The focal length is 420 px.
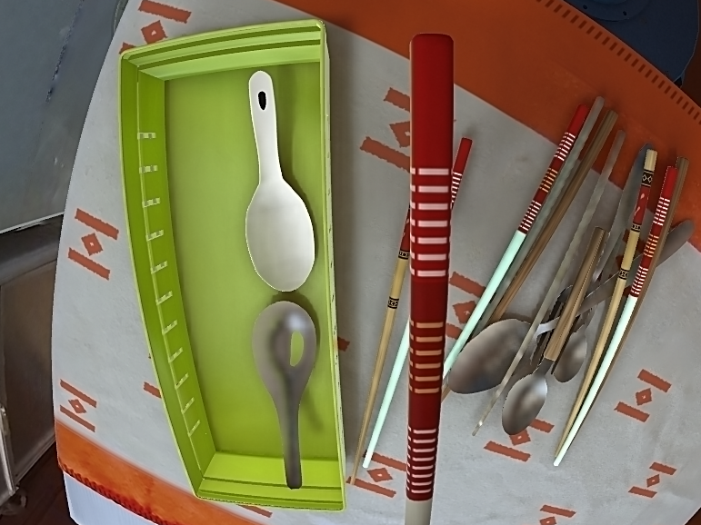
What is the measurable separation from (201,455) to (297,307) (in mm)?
143

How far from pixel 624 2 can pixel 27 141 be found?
1089mm

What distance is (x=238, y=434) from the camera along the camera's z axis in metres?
0.297

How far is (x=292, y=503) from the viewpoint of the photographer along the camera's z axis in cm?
26.2

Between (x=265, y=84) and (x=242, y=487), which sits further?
(x=242, y=487)

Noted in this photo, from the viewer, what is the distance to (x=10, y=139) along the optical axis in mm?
517

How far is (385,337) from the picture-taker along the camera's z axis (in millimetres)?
262

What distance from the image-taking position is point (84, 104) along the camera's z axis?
66.9 centimetres

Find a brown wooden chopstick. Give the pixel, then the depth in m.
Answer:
(681, 166), 0.200 m

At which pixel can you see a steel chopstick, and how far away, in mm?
[565,262], 235 mm

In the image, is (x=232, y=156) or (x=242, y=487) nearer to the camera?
(x=232, y=156)

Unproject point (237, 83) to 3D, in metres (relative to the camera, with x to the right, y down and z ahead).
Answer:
(-0.068, -0.107, 0.231)

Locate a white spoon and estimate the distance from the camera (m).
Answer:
(270, 209), 0.246 m

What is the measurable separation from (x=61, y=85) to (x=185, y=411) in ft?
2.154

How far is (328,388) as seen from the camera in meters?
0.279

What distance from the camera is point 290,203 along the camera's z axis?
0.245 m

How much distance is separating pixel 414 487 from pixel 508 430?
215 millimetres

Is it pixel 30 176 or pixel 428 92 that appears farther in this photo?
pixel 30 176

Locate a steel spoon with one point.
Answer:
[529, 389]

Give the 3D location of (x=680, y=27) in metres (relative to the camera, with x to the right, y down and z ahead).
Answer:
(0.640, -0.488, 0.564)

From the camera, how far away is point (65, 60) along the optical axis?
558 millimetres
